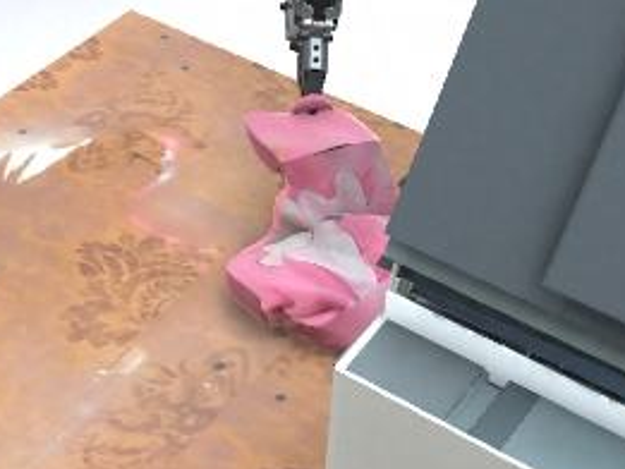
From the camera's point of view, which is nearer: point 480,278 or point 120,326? point 480,278
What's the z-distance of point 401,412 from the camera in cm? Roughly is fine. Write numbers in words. seventy-three centimetres
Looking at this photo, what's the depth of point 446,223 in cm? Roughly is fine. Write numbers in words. seventy-two centimetres
